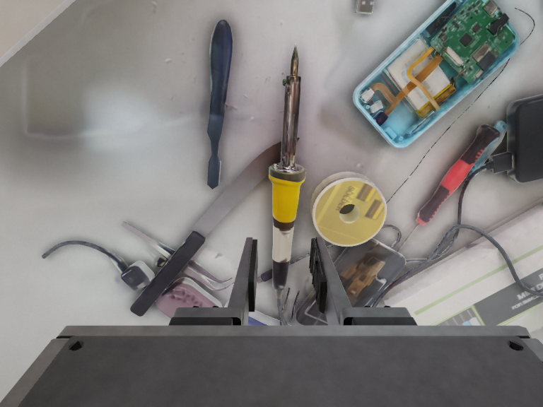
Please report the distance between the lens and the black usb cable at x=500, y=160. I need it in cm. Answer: 30.1 cm
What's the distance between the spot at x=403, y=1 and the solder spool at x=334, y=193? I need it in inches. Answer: 6.1 in
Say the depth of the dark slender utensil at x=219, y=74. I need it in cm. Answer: 27.1 cm
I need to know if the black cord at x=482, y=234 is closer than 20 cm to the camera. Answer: no
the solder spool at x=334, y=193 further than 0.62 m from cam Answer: no
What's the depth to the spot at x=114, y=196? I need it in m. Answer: 0.324 m
